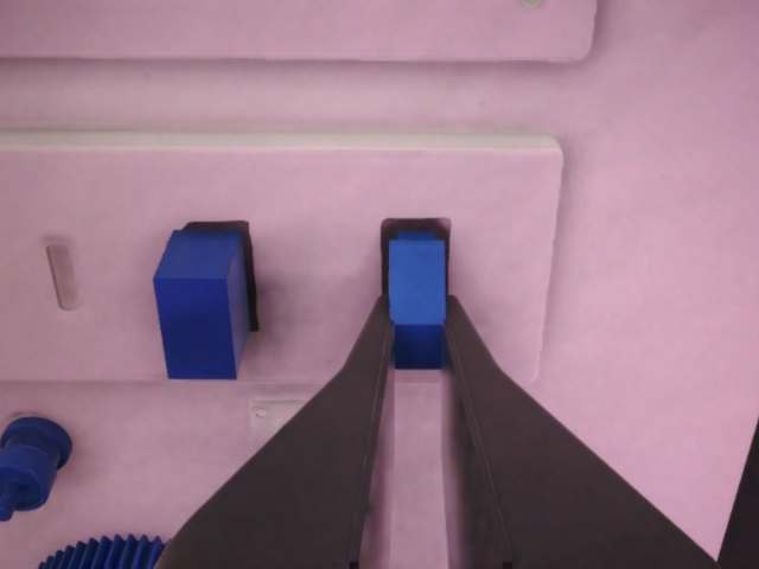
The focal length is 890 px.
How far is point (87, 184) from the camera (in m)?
0.15
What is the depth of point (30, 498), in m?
0.19
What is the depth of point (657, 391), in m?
0.19
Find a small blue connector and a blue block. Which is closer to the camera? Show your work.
Small blue connector: at (25, 464), depth ~ 18.0 cm
Blue block: at (422, 334), depth ~ 14.6 cm
Comparison: 14.6 < 18.0
Closer: blue block
